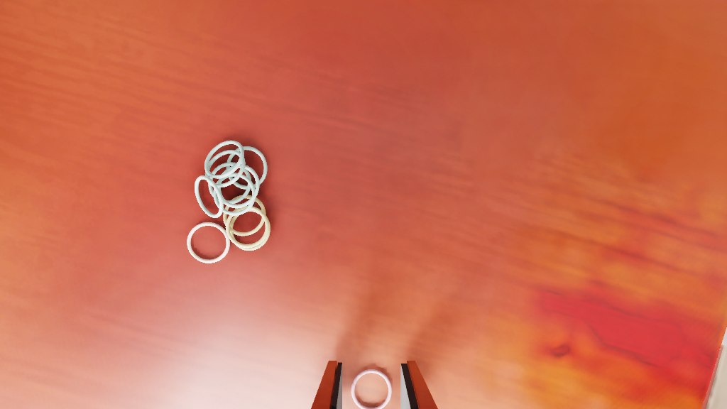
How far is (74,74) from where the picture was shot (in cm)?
19.5

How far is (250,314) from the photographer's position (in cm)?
19.8

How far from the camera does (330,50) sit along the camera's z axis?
195 mm

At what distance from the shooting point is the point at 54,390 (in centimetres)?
19.8

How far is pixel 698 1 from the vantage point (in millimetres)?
194

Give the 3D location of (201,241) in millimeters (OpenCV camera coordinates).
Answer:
(-79, 18, 197)

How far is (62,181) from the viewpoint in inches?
7.73

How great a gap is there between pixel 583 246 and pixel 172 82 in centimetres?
21.7

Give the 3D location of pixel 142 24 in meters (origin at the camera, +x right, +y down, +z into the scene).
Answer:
(-0.107, -0.087, 0.195)

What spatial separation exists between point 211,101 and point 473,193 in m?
0.135

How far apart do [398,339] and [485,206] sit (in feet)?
0.256

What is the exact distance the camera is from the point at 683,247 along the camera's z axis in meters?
0.197

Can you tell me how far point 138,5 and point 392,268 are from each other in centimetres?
17.8

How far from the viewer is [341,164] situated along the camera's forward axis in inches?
7.71
